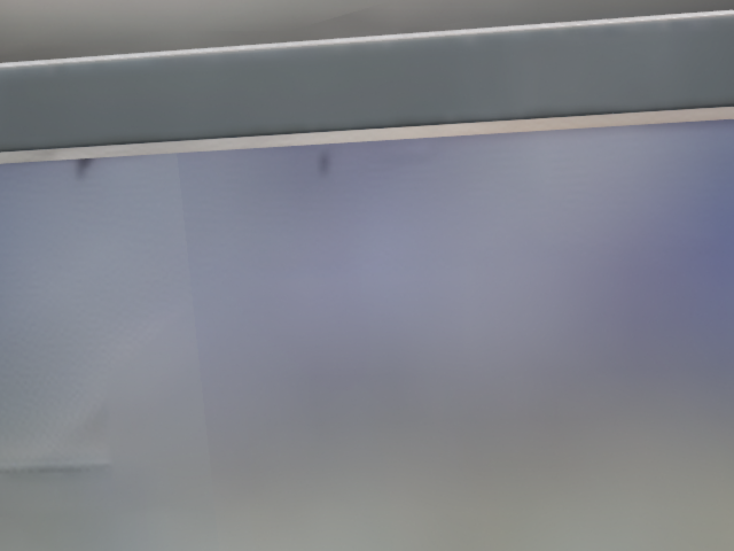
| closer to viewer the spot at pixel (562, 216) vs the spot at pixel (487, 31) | The spot at pixel (487, 31). |
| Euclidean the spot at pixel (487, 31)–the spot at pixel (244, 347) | 23 cm. |
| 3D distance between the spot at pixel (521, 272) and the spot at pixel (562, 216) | 3 cm. |
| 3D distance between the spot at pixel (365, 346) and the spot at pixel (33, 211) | 17 cm. |
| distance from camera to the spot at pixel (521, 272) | 54 cm. |
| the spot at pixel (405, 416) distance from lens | 56 cm. |
